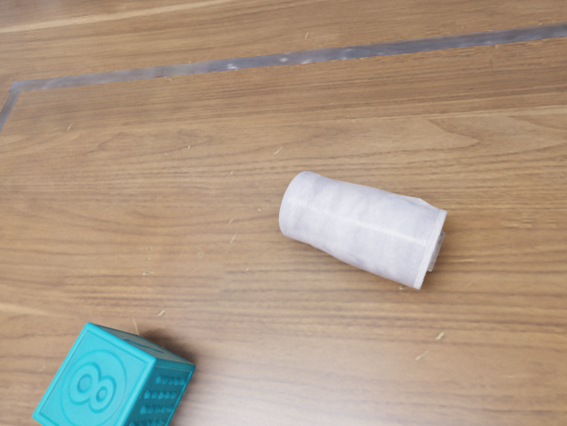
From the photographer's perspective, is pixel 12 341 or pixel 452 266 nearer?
pixel 452 266

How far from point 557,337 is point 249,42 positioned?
1.150ft

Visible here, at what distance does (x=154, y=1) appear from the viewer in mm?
448

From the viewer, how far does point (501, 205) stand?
0.845ft

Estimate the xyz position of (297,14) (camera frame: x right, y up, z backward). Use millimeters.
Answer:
(14, 201, -384)

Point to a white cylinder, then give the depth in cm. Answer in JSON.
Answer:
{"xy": [327, 224], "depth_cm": 22.9}

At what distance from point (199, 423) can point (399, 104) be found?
276mm

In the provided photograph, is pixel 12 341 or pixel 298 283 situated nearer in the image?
pixel 298 283

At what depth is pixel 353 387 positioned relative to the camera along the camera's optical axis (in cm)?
22.9

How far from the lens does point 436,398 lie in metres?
0.22

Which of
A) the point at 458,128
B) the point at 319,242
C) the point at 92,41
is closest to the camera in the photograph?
the point at 319,242

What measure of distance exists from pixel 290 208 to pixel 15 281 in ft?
0.81

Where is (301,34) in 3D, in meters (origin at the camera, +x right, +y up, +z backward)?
(0.018, 0.174, -0.371)

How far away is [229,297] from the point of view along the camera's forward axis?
0.888ft

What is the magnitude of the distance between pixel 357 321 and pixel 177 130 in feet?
0.76

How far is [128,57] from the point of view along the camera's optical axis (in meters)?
0.41

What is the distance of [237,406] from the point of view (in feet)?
0.78

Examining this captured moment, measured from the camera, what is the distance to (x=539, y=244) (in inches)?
9.52
